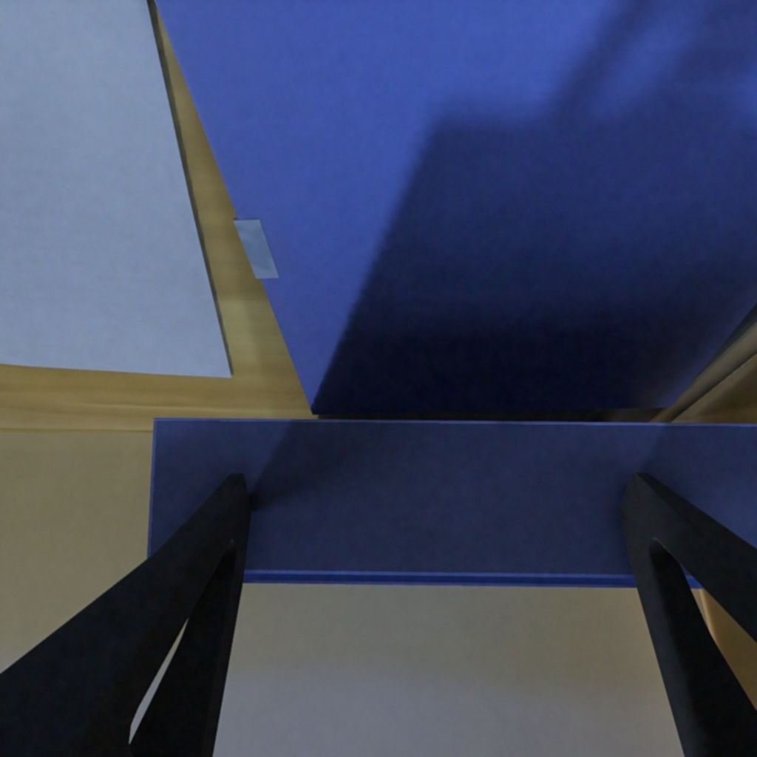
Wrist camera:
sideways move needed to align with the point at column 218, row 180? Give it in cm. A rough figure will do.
Left by 8 cm
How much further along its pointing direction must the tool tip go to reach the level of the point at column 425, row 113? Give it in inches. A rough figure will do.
Approximately 4 in
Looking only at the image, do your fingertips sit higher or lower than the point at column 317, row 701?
Higher
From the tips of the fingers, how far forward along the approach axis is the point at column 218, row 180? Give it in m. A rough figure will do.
Approximately 0.15 m
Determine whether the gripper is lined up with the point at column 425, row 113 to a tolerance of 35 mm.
No
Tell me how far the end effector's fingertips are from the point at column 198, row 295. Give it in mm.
Approximately 217 mm
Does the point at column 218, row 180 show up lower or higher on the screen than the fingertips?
Higher
